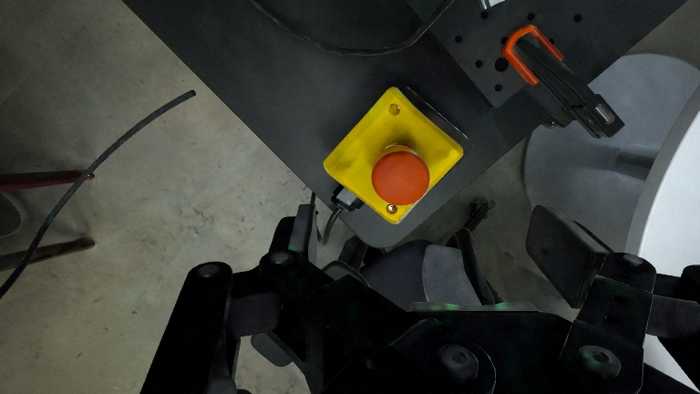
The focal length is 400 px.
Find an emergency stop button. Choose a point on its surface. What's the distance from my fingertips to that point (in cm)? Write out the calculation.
Where the fingertips would meet: pixel (417, 212), depth ≈ 17.0 cm
Emergency stop button: pixel (405, 168), depth ≈ 24.6 cm
Forward = object depth - fingertip depth = 24.6 - 17.0 = 7.6 cm
Right of the fingertips ≈ 0.5 cm
Down from the fingertips ≈ -2.5 cm
Total distance = sqrt(forward^2 + right^2 + down^2) = sqrt(7.6^2 + 0.5^2 + (-2.5)^2) = 8.0 cm
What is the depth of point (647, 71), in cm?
108.9
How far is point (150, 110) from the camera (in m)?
1.142
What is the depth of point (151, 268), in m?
1.272
